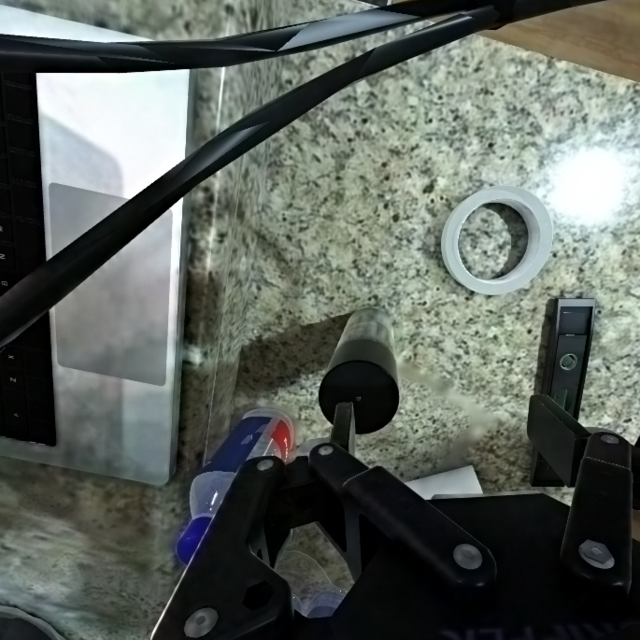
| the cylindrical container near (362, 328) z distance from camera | 29cm |
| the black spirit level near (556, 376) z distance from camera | 34cm |
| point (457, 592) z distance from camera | 6cm |
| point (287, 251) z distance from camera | 39cm |
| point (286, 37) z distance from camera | 8cm |
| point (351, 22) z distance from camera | 8cm |
